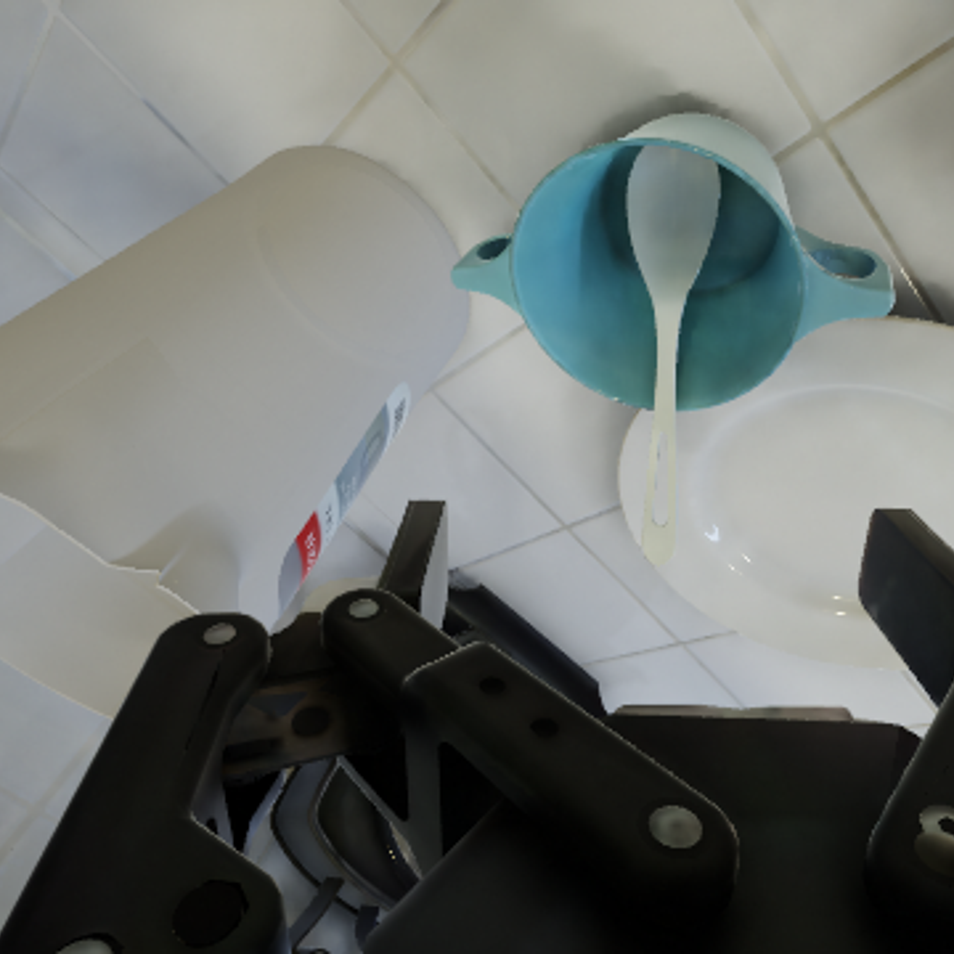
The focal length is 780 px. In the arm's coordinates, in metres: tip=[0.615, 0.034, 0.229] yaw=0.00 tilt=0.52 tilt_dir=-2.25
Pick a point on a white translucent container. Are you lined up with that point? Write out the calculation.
White translucent container: at (245, 306)
Going straight down, the gripper lands at: (756, 200)
Offset right in the picture ≈ -0.144 m
Offset up in the picture ≈ -0.016 m
Picture right, in the arm's axes = (cos(yaw), sin(yaw)) = (cos(0.00), sin(0.00)) = (1.000, 0.000)
Picture up, in the arm's axes = (-sin(yaw), cos(yaw)) = (0.000, 1.000)
Move = offset right * picture right + offset up * picture up = -0.144 * (1.000, 0.000) + (-0.016) * (0.000, 1.000) = (-0.144, -0.016) m
New position = tip + move = (0.615, 0.034) + (-0.144, -0.016) = (0.471, 0.018) m
Length of the move = sqrt((-0.144)^2 + (-0.016)^2) = 0.145 m
Lined up (within 0.02 m)? 0.145 >= 0.02, so no
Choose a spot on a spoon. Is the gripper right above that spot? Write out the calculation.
Spoon: at (690, 210)
Going straight down, the gripper lands at: (756, 200)
Offset right in the picture ≈ -0.021 m
Offset up in the picture ≈ -0.004 m
Picture right, in the arm's axes = (cos(yaw), sin(yaw)) = (cos(0.00), sin(0.00)) = (1.000, 0.000)
Picture up, in the arm's axes = (-sin(yaw), cos(yaw)) = (0.000, 1.000)
Move = offset right * picture right + offset up * picture up = -0.021 * (1.000, 0.000) + (-0.004) * (0.000, 1.000) = (-0.021, -0.004) m
New position = tip + move = (0.615, 0.034) + (-0.021, -0.004) = (0.594, 0.030) m
Length of the move = sqrt((-0.021)^2 + (-0.004)^2) = 0.021 m
Lined up (within 0.02 m)? 0.021 >= 0.02, so no
